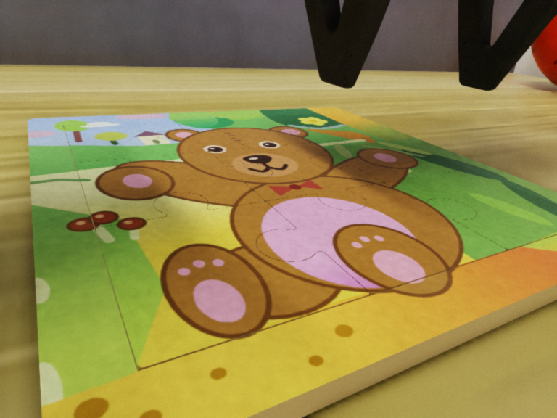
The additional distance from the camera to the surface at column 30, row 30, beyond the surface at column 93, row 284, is 21.6 cm.
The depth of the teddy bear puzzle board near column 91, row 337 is 5.9 cm.
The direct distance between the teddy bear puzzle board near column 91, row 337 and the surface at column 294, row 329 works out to 3.0 cm.
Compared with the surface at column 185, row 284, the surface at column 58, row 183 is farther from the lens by 3.3 cm.
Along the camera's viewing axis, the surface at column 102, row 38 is 31.0 cm out.
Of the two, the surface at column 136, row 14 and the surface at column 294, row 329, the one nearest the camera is the surface at column 294, row 329.
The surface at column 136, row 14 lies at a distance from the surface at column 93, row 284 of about 30.4 cm.
